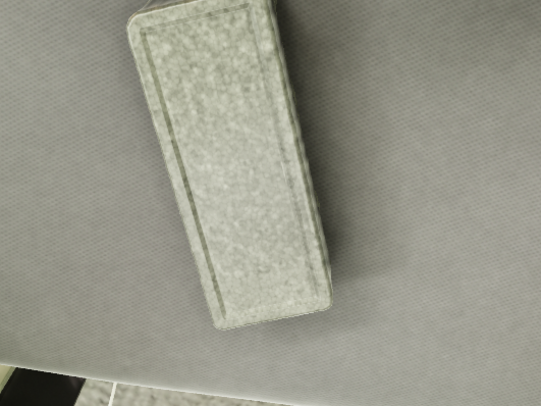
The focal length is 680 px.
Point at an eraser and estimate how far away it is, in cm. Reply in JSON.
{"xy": [191, 81], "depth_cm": 23.3}
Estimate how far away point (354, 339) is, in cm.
30.6
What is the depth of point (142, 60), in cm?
22.9
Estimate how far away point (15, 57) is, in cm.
25.8
